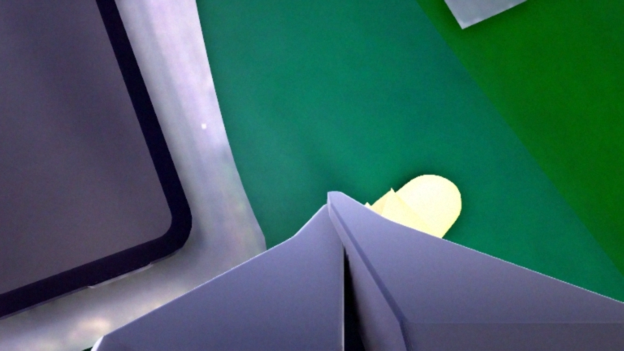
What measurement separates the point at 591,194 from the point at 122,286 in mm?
223

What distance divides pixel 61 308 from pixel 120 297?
0.02 meters

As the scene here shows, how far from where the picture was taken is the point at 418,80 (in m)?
0.28

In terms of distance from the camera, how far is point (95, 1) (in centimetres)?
24.1

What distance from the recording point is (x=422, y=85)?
279 mm

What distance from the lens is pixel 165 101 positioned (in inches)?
9.94

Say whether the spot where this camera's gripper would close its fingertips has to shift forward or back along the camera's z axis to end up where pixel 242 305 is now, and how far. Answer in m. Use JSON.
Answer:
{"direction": "back", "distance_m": 0.066}

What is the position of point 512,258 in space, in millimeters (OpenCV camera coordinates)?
(93, 39, 263)

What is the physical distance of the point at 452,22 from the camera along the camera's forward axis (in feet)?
0.96

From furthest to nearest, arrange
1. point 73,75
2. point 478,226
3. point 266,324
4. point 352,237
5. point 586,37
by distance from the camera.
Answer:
1. point 586,37
2. point 478,226
3. point 73,75
4. point 352,237
5. point 266,324

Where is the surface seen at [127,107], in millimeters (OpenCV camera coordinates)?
(-75, -28, 231)

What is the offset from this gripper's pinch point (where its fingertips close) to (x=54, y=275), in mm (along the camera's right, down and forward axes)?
(-99, 26, 93)

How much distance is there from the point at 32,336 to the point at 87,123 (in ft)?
0.28

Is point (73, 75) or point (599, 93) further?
point (599, 93)

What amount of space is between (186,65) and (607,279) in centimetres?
22.0

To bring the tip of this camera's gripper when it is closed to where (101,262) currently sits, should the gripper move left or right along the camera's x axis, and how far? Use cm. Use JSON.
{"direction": "left", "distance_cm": 8.4}

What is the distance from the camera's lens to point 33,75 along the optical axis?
0.750 ft

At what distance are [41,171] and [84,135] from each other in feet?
0.07

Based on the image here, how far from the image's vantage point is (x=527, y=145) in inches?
11.08

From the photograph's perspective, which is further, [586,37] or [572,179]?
[586,37]

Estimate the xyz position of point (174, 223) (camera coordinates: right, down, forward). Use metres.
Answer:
(-0.054, 0.019, 0.223)

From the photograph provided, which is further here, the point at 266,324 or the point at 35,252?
the point at 35,252

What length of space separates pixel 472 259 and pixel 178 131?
0.687ft

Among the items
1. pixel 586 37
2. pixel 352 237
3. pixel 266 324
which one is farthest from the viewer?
pixel 586 37

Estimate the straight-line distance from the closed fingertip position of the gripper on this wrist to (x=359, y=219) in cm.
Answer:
3.8

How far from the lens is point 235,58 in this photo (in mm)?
267

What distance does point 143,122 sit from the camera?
23.2 centimetres
